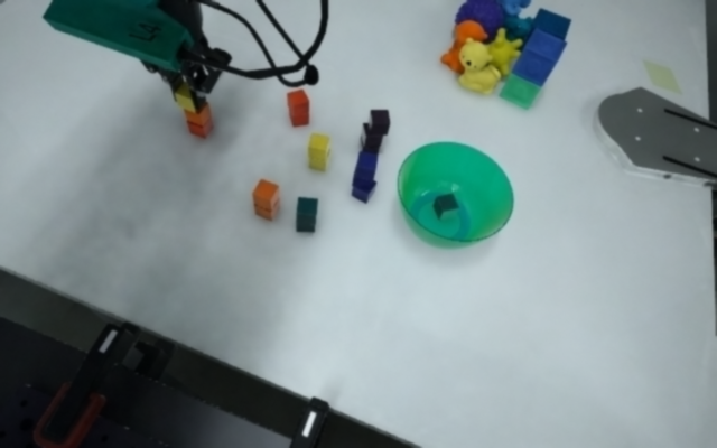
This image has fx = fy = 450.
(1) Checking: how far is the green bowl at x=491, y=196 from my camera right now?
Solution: The camera is 62.4 cm from the green bowl at x=491, y=196.
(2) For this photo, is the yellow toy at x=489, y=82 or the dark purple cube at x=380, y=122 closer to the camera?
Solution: Closer: the dark purple cube
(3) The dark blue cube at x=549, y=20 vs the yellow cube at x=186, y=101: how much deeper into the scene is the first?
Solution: 12.9 cm, approximately.
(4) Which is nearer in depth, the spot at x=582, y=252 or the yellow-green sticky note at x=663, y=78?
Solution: The spot at x=582, y=252 is closest.
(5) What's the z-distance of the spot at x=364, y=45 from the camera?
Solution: It's roughly 81.2 cm from the lens.
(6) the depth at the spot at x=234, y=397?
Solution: Approximately 119.0 cm.
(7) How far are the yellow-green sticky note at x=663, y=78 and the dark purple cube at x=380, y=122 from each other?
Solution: That's roughly 61.0 cm.
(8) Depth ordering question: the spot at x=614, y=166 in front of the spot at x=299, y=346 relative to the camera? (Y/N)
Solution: N
